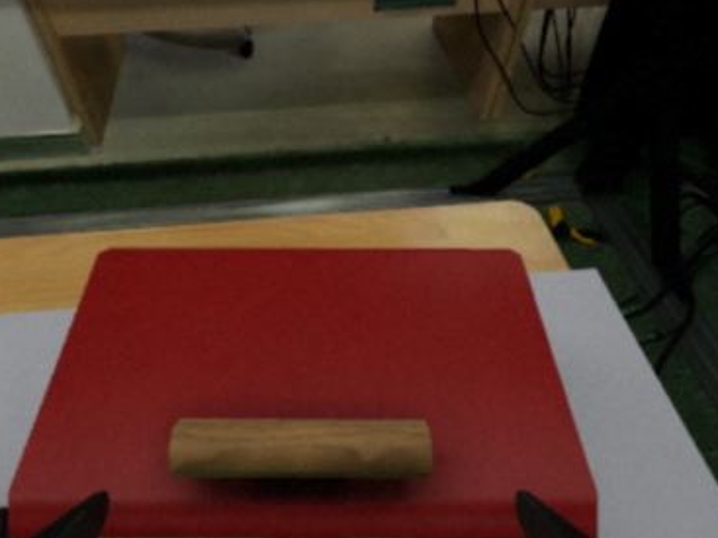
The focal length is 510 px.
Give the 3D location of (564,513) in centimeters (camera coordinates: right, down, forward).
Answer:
(6.8, 8.2, 18.1)

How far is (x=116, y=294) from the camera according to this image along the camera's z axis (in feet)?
0.717

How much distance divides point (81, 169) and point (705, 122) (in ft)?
5.468

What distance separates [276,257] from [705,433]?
106.1cm

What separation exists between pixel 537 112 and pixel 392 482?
1.537 metres

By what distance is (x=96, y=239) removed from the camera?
1.377 feet

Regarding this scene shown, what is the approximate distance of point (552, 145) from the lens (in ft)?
4.021

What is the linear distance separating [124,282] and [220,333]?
2.11 inches

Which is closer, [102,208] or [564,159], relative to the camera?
[102,208]

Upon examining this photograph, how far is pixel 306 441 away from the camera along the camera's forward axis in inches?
6.18

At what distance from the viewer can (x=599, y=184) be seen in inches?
52.18

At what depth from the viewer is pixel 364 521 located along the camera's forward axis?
0.578ft

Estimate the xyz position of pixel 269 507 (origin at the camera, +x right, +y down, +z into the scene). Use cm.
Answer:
(-3.2, 8.0, 17.3)

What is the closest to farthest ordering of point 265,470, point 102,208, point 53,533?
point 53,533
point 265,470
point 102,208

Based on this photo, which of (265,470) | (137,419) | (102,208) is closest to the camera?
(265,470)

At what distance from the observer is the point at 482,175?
4.635 feet

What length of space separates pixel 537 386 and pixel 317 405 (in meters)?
0.085

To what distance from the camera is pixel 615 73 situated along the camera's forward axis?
123.4cm

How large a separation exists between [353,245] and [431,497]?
0.275m

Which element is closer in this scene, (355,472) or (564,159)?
(355,472)

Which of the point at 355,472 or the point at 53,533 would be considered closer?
the point at 53,533

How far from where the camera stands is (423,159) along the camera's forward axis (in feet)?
4.665

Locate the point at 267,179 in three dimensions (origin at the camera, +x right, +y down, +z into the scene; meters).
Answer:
(-0.254, -0.243, 1.342)
